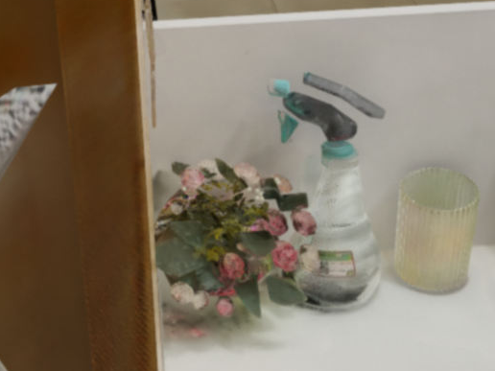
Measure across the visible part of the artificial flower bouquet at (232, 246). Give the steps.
Real size ≈ 13.2 cm
Edges: (223, 316), (244, 163)
Size in pixels = sqrt((244 - 223)^2 + (316 - 163)^2) = 154 px
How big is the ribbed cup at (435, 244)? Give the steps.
Real size ≈ 10.7 cm
Edges: (432, 290), (441, 167)
Size in pixels = sqrt((441 - 432)^2 + (290 - 167)^2) = 123 px
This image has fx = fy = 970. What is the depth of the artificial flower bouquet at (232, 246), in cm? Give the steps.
Depth = focal length * real size / size in pixels = 970 * 13.2 / 154 = 83.1 cm
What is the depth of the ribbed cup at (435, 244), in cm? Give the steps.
Depth = focal length * real size / size in pixels = 970 * 10.7 / 123 = 84.4 cm
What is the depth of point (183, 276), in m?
0.790
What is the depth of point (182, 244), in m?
0.773
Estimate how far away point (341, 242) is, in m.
0.807
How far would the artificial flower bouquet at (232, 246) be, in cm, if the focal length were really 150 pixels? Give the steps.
Depth = focal length * real size / size in pixels = 150 * 13.2 / 154 = 12.9 cm
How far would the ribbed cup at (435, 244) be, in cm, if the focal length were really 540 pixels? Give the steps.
Depth = focal length * real size / size in pixels = 540 * 10.7 / 123 = 47.0 cm
